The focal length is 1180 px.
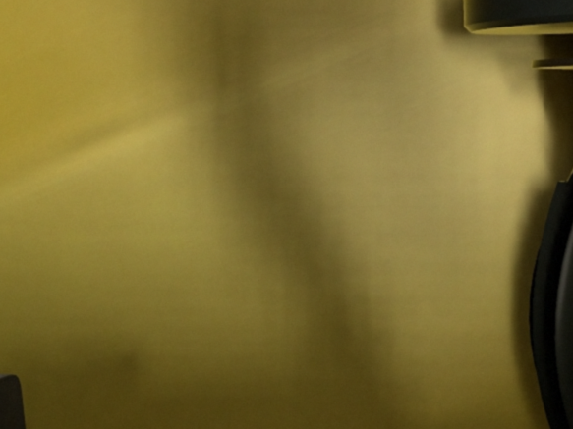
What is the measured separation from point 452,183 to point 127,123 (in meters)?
0.060

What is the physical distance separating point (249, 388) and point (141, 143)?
49 mm

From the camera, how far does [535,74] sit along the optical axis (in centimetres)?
21.1

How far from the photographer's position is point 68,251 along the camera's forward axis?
0.716ft

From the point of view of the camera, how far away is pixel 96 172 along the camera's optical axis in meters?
0.216

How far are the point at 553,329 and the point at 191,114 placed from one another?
7.5 centimetres

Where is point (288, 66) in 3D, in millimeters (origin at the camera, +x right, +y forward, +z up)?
(0, 212, 27)

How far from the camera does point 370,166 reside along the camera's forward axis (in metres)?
0.214

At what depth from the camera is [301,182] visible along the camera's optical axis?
0.705ft

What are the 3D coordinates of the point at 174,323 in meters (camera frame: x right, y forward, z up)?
(-0.021, 0.219, -0.020)

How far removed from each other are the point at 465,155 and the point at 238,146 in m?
0.041

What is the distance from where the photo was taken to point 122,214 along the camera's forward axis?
8.54 inches

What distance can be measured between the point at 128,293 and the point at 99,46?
0.148 feet

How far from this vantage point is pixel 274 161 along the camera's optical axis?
215mm

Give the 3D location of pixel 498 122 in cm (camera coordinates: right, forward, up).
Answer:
(3.8, 21.2, 1.7)

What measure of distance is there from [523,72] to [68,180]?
0.085 meters

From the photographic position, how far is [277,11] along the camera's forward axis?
211 millimetres

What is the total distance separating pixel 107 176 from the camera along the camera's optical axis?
0.216 m
